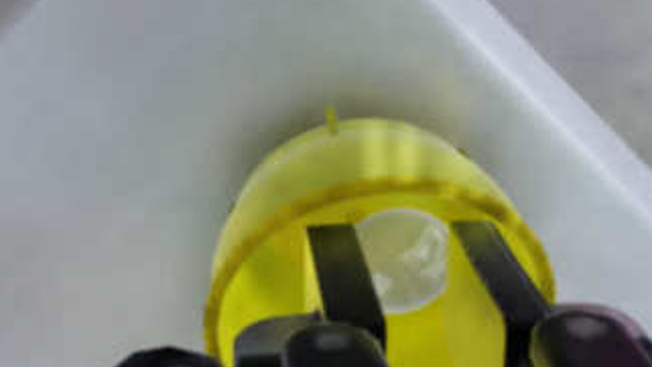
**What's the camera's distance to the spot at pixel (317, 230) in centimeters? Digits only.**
16.6

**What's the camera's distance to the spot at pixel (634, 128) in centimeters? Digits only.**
46.5

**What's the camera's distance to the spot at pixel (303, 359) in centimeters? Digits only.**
12.2

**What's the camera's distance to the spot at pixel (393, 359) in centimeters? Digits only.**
21.0

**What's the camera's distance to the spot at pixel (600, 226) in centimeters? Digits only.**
21.9

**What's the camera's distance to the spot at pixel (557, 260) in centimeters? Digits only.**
22.3

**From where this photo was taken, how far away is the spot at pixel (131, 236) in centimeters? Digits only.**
20.7

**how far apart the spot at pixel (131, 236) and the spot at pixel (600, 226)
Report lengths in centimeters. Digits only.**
9.3

